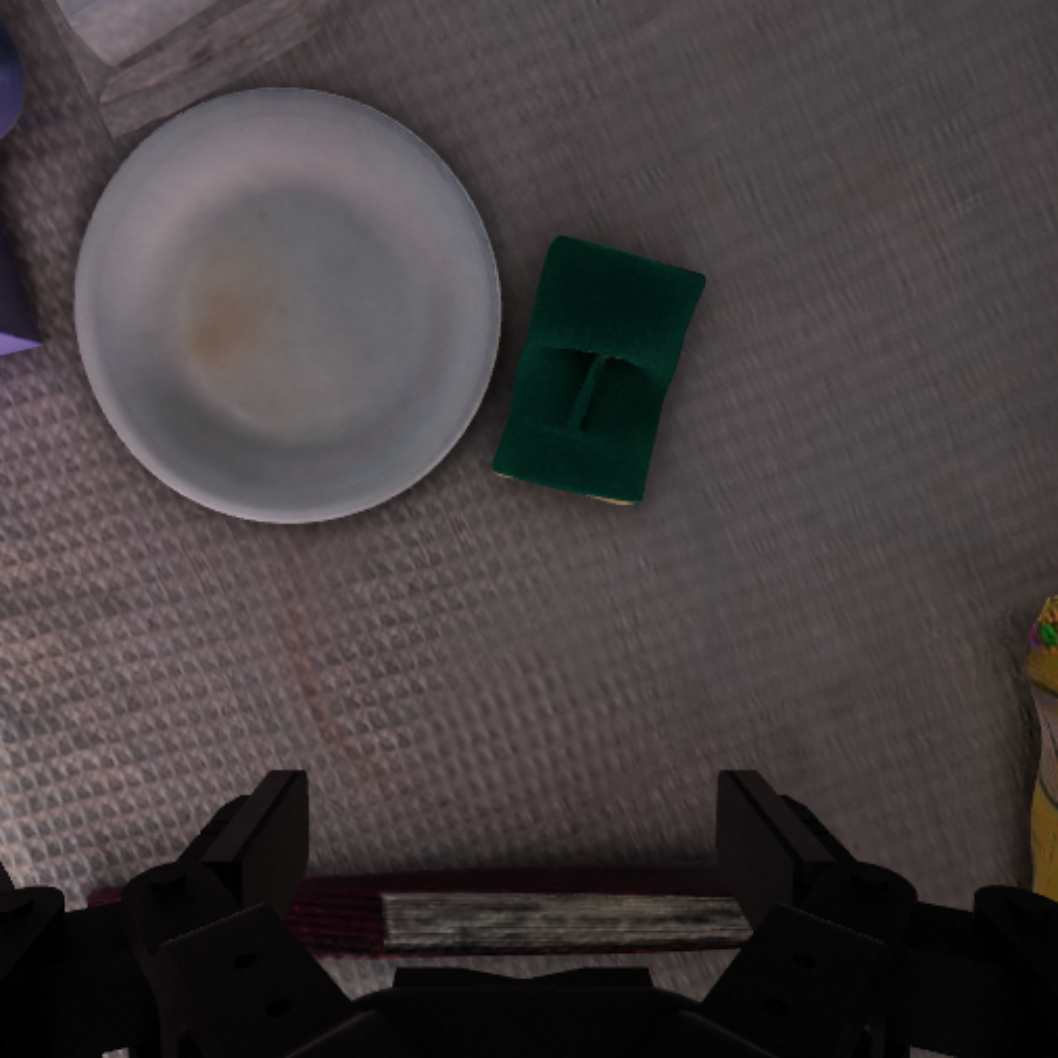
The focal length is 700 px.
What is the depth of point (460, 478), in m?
0.306
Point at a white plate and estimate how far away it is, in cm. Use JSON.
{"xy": [249, 301], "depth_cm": 29.8}
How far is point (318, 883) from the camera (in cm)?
31.2
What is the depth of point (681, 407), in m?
0.305
